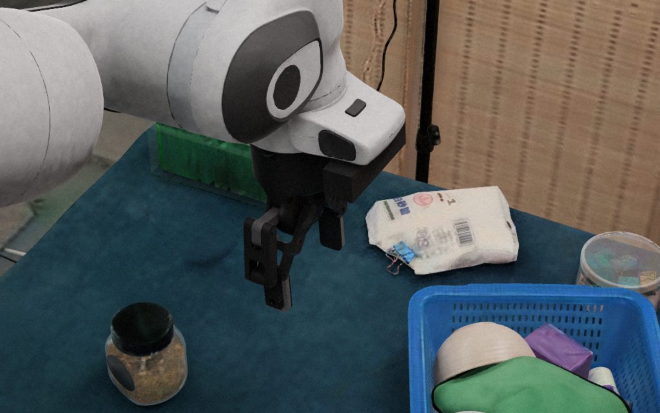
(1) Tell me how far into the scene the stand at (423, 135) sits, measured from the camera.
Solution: 6.5 feet
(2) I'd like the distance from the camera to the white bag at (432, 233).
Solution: 5.3 feet
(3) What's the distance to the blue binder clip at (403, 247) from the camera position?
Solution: 5.3 feet
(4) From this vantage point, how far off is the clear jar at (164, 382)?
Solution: 4.6 feet
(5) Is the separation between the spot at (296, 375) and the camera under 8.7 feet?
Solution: yes
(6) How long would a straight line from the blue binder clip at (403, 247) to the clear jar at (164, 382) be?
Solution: 1.2 feet
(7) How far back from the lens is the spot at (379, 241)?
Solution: 5.3 feet
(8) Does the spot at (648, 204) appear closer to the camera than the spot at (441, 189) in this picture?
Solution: no
